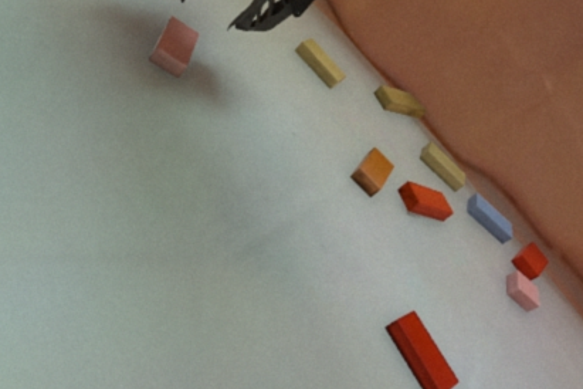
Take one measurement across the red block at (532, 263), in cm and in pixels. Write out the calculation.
Real size ≈ 3.2 cm
Endpoints: (520, 251), (541, 272)
Size in the image = √((541 - 520)² + (272 - 251)²) = 30 px
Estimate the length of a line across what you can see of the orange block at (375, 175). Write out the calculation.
Real size ≈ 2.9 cm
Endpoints: (361, 161), (384, 183)
Size in the image = √((384 - 361)² + (183 - 161)²) = 32 px
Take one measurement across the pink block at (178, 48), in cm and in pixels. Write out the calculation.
Real size ≈ 2.8 cm
Endpoints: (159, 38), (191, 55)
Size in the image = √((191 - 159)² + (55 - 38)²) = 36 px
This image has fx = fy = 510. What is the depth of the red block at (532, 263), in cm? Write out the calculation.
Depth = focal length × real size / size in the image = 510 × 3.2 / 30 = 54.4 cm
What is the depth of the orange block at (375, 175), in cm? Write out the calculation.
Depth = focal length × real size / size in the image = 510 × 2.9 / 32 = 46.2 cm
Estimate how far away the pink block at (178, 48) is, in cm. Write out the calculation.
Depth = focal length × real size / size in the image = 510 × 2.8 / 36 = 39.7 cm
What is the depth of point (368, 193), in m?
0.473
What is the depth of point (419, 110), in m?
0.645
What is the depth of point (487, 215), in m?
0.573
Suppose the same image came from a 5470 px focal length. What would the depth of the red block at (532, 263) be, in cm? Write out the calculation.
Depth = focal length × real size / size in the image = 5470 × 3.2 / 30 = 583.5 cm
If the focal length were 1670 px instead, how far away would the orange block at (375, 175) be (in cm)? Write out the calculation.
Depth = focal length × real size / size in the image = 1670 × 2.9 / 32 = 151.3 cm
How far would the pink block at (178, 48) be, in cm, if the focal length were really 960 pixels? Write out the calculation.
Depth = focal length × real size / size in the image = 960 × 2.8 / 36 = 74.7 cm
